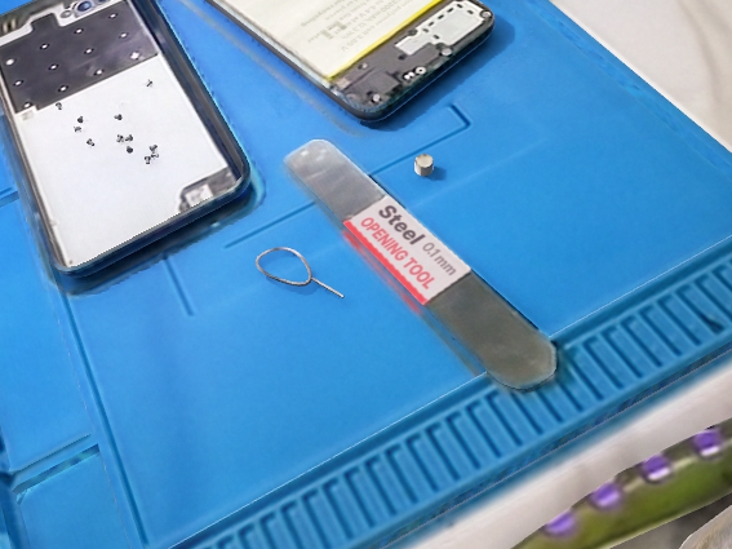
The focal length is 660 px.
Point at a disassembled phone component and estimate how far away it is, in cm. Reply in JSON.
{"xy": [140, 204], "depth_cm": 24.0}
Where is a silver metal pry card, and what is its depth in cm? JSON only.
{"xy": [517, 350], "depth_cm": 18.9}
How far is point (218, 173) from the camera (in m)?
0.241
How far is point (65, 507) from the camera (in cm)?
19.1
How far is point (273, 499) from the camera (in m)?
0.180
